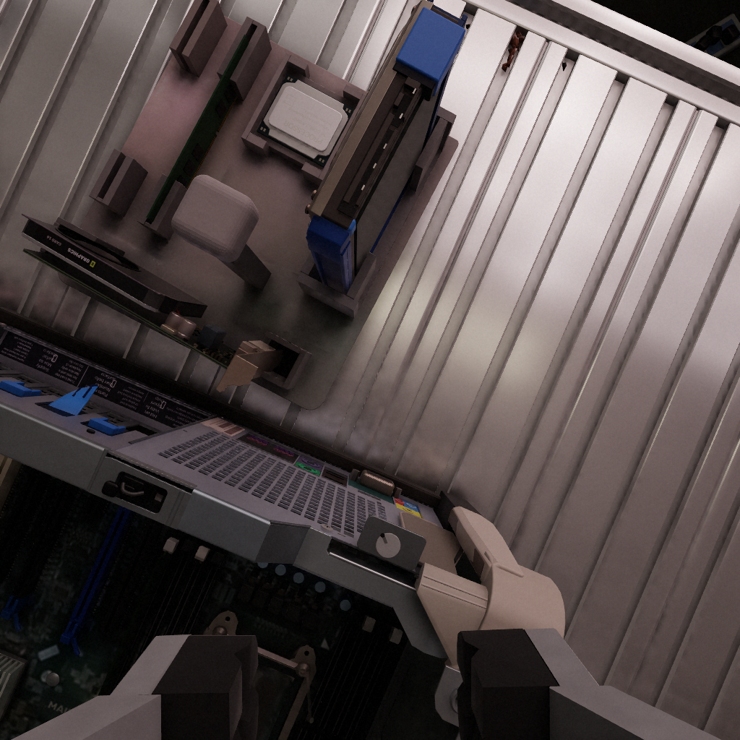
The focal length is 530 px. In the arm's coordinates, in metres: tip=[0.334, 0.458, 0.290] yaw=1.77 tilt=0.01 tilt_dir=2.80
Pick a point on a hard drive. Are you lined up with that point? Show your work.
Hard drive: pixel (427, 56)
Going straight down, the gripper lands at: (357, 441)
Gap right in the image ≈ 0.031 m
Gap up in the image ≈ 0.176 m
Image right, in the arm's axes = (cos(yaw), sin(yaw)) = (cos(1.77), sin(1.77)) = (-0.198, 0.980)
Image up, in the arm's axes = (-sin(yaw), cos(yaw)) = (-0.980, -0.198)
Move = gap right × image right + gap up × image up = 0.031 × (-0.198, 0.980) + 0.176 × (-0.980, -0.198) = (-0.179, -0.004) m
Target = tip + move = (0.334, 0.458) + (-0.179, -0.004) = (0.155, 0.454) m
Length of the move = √((-0.179)² + (-0.004)²) = 0.179 m
Lined up (within 0.02 m)? 0.179 ≥ 0.02, so no
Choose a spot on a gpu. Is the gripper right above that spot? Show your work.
Gpu: pixel (108, 277)
Going straight down, the gripper lands at: (357, 441)
Gap right in the image ≈ -0.135 m
Gap up in the image ≈ 0.103 m
Image right, in the arm's axes = (cos(yaw), sin(yaw)) = (cos(1.77), sin(1.77)) = (-0.198, 0.980)
Image up, in the arm's axes = (-sin(yaw), cos(yaw)) = (-0.980, -0.198)
Move = gap right × image right + gap up × image up = -0.135 × (-0.198, 0.980) + 0.103 × (-0.980, -0.198) = (-0.074, -0.153) m
Target = tip + move = (0.334, 0.458) + (-0.074, -0.153) = (0.260, 0.305) m
Length of the move = √((-0.074)² + (-0.153)²) = 0.170 m
Lined up (within 0.02 m)? 0.170 ≥ 0.02, so no
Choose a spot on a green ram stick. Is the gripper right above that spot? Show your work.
Green ram stick: pixel (212, 113)
Going straight down, the gripper lands at: (357, 441)
Gap right in the image ≈ -0.092 m
Gap up in the image ≈ 0.220 m
Image right, in the arm's axes = (cos(yaw), sin(yaw)) = (cos(1.77), sin(1.77)) = (-0.198, 0.980)
Image up, in the arm's axes = (-sin(yaw), cos(yaw)) = (-0.980, -0.198)
Move = gap right × image right + gap up × image up = -0.092 × (-0.198, 0.980) + 0.220 × (-0.980, -0.198) = (-0.197, -0.134) m
Target = tip + move = (0.334, 0.458) + (-0.197, -0.134) = (0.137, 0.324) m
Length of the move = √((-0.197)² + (-0.134)²) = 0.238 m
Lined up (within 0.02 m)? 0.238 ≥ 0.02, so no
